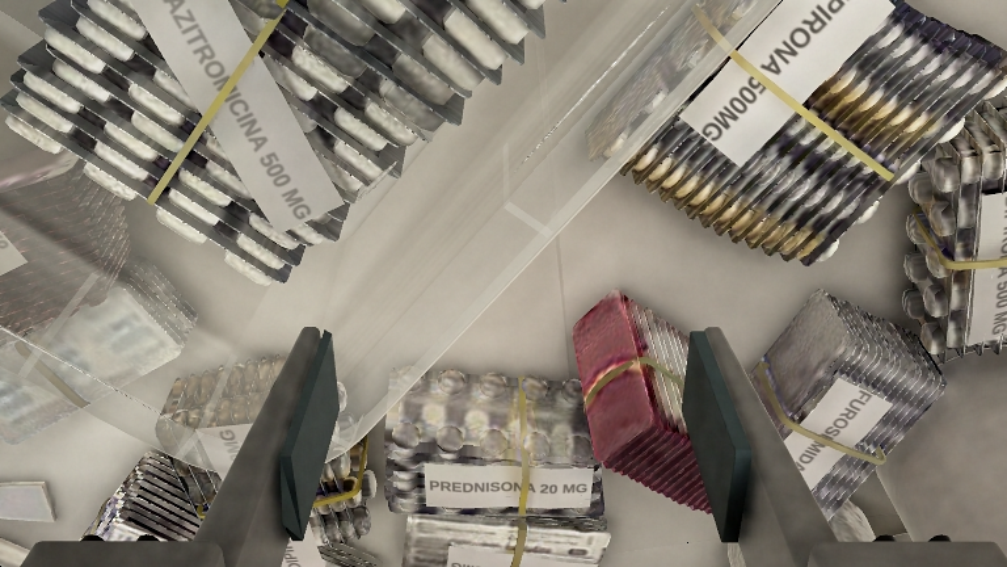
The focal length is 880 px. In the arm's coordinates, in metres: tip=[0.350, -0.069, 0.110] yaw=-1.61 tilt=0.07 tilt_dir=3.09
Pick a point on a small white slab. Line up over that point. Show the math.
Small white slab: at (21, 494)
Going straight down, the gripper lands at: (508, 128)
Gap right in the image ≈ -0.226 m
Gap up in the image ≈ -0.181 m
Image right, in the arm's axes = (cos(yaw), sin(yaw)) = (cos(-1.61), sin(-1.61)) = (-0.039, -0.999)
Image up, in the arm's axes = (-sin(yaw), cos(yaw)) = (0.999, -0.039)
Move = gap right × image right + gap up × image up = -0.226 × (-0.039, -0.999) + (-0.181) × (0.999, -0.039) = (-0.172, 0.233) m
Goal = tip + move = (0.350, -0.069) + (-0.172, 0.233) = (0.178, 0.164) m
Distance to move = √((-0.172)² + 0.233²) = 0.290 m
Lined up before the move (within 0.02 m)? 0.290 ≥ 0.02, so no
